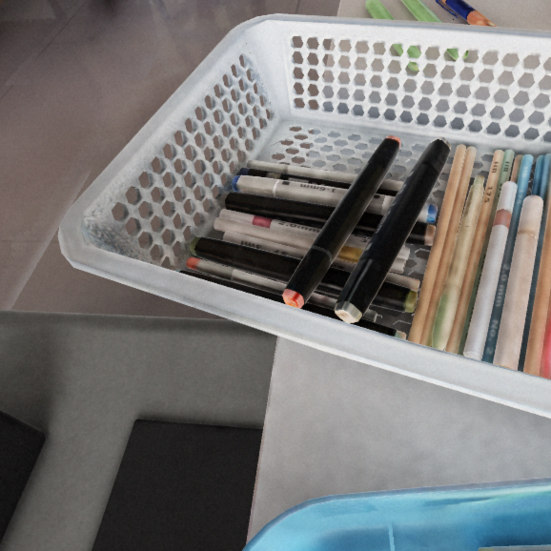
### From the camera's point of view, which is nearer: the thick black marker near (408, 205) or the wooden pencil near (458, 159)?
The thick black marker

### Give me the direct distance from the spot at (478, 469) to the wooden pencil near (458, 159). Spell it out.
Twenty-one centimetres

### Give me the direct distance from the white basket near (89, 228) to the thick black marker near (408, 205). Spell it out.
Eighteen centimetres

